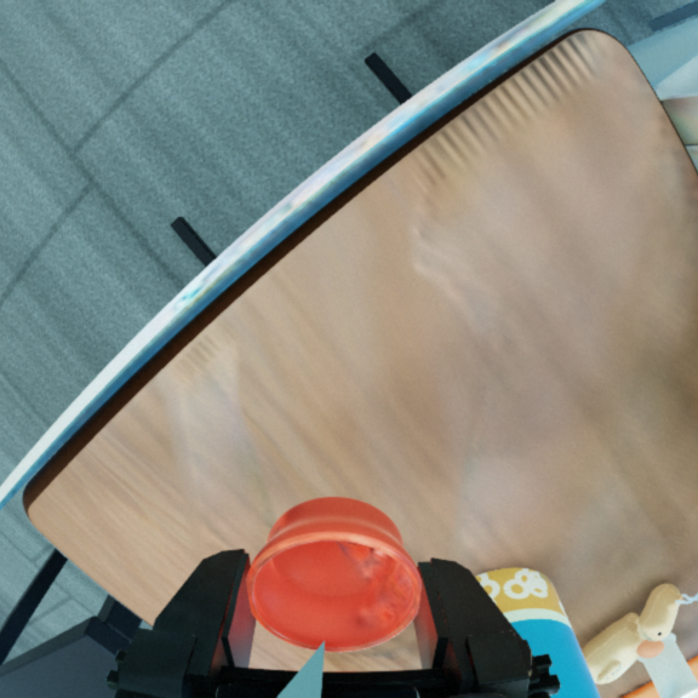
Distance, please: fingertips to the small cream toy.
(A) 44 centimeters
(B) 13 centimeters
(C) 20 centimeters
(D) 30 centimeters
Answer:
C
